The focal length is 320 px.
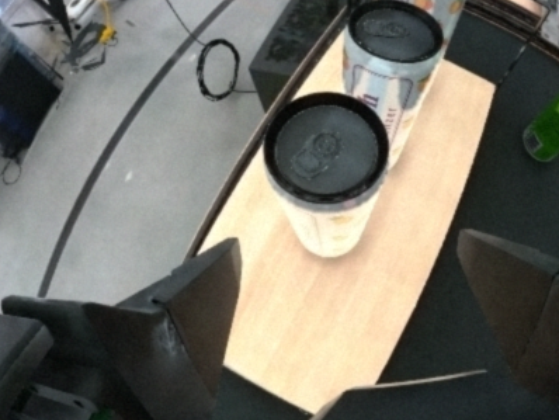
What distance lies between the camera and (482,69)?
34.9 centimetres

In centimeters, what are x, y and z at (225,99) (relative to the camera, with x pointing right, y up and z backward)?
(-26.2, 51.6, -141.6)

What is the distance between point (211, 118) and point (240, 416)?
130.7 cm

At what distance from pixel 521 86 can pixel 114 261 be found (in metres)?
1.496

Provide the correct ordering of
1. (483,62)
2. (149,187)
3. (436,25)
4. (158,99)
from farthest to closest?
1. (158,99)
2. (149,187)
3. (483,62)
4. (436,25)

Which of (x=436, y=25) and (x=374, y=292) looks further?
(x=374, y=292)

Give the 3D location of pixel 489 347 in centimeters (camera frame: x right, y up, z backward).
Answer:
(21.6, -14.6, -25.8)

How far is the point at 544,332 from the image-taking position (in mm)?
55

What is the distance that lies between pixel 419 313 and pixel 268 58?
69.4 centimetres

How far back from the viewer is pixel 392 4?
154 millimetres

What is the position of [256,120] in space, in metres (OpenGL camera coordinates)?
(-0.107, 0.392, -1.354)

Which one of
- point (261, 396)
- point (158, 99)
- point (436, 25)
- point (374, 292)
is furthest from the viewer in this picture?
point (158, 99)

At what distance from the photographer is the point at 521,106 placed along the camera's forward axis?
32.5cm

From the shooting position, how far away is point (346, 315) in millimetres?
254

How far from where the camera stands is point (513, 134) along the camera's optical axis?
1.038 feet

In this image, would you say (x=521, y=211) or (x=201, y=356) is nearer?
(x=201, y=356)

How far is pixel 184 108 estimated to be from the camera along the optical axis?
56.74 inches

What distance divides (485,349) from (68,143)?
2003mm

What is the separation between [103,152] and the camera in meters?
1.463

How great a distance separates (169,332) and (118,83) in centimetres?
193.9

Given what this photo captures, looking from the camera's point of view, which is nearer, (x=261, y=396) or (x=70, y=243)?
(x=261, y=396)

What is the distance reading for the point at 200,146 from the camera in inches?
53.65

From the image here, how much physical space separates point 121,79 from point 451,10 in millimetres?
1873
